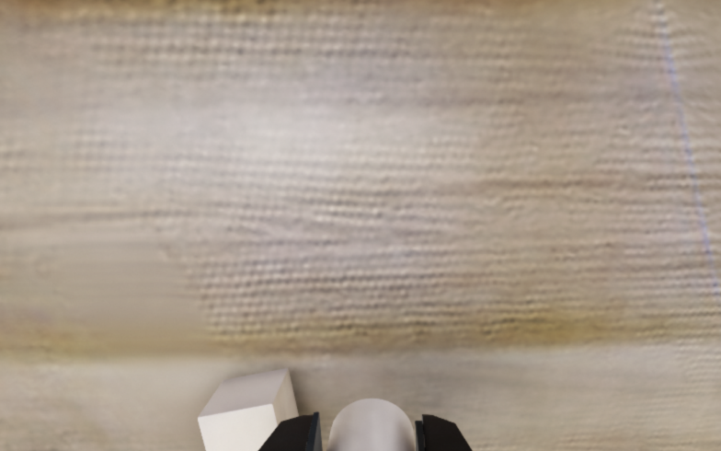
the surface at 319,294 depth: 20.7 cm.
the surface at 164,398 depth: 21.8 cm.
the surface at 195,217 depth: 20.5 cm.
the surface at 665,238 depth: 19.6 cm.
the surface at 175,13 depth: 19.2 cm.
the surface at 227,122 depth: 19.8 cm.
